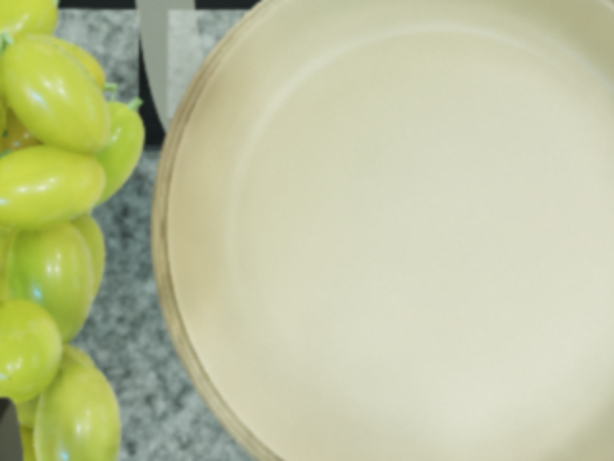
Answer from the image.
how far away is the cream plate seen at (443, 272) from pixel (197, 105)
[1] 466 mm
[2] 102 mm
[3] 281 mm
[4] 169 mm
[2]
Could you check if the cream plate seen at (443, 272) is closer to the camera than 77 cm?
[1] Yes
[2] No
[1]
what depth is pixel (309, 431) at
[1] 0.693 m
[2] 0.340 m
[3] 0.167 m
[2]
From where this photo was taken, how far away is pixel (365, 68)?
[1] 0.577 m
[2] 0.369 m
[2]
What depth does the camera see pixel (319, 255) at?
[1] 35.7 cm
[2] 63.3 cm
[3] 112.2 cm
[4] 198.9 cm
[1]
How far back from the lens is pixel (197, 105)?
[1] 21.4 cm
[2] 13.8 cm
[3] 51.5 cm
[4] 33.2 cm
[4]
